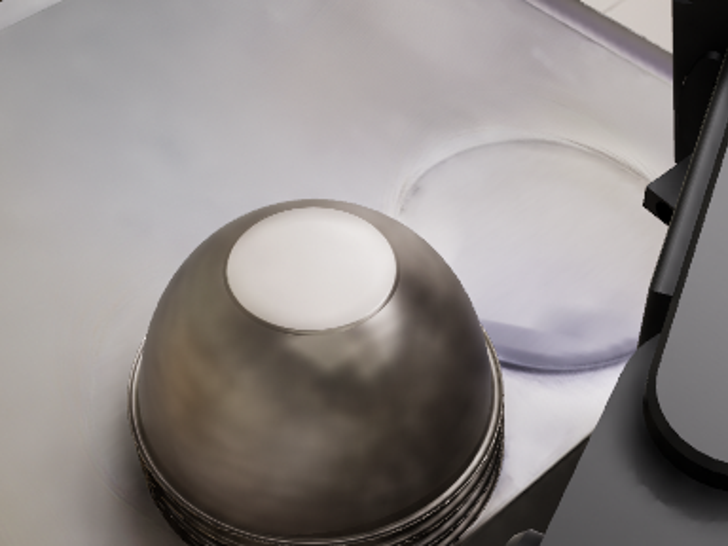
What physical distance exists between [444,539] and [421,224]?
0.668ft

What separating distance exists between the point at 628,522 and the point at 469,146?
1.608 ft

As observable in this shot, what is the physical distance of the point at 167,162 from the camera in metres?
0.756

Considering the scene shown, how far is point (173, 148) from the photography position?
0.764m

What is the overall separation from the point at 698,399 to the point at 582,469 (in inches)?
1.24

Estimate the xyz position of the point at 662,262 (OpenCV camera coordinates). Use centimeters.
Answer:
(7.8, -0.3, 33.7)

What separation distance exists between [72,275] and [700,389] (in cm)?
45.9

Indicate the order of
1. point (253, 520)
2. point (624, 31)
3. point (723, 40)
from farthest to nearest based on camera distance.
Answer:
point (624, 31)
point (253, 520)
point (723, 40)

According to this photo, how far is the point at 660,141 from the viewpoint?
771 mm

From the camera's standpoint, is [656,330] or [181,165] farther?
[181,165]

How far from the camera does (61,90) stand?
0.801 meters

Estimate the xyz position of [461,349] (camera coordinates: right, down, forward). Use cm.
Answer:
(4.2, 3.3, 55.3)

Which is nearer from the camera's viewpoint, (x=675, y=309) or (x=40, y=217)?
(x=675, y=309)

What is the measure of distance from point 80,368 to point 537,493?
238 millimetres

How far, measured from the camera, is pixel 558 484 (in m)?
0.631

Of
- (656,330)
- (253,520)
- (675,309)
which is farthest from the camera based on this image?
(253,520)

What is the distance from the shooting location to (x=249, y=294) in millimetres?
533

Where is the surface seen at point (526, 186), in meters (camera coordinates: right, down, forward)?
(0.094, -0.050, 0.743)

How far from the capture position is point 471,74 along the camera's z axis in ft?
2.667

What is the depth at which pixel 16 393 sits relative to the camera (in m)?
0.639

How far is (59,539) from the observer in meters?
0.582

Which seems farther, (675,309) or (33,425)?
(33,425)

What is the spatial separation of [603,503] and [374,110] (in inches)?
20.34
